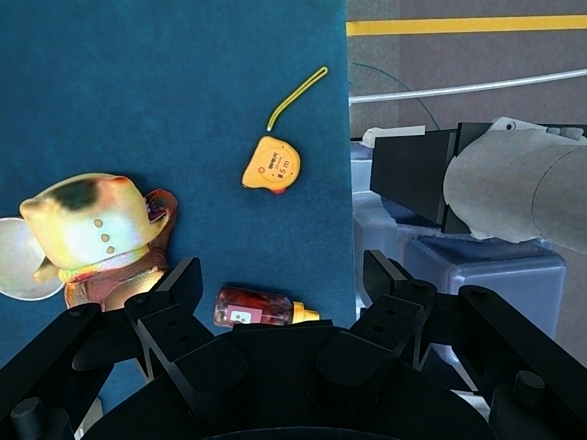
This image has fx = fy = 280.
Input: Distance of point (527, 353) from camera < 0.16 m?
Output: Yes.
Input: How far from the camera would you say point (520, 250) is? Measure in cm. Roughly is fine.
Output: 50
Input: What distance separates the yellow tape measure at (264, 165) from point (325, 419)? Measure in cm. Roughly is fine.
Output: 35
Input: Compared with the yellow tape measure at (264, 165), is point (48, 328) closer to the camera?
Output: Yes.
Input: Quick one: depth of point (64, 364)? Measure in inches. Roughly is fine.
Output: 3
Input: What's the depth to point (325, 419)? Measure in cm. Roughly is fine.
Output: 6
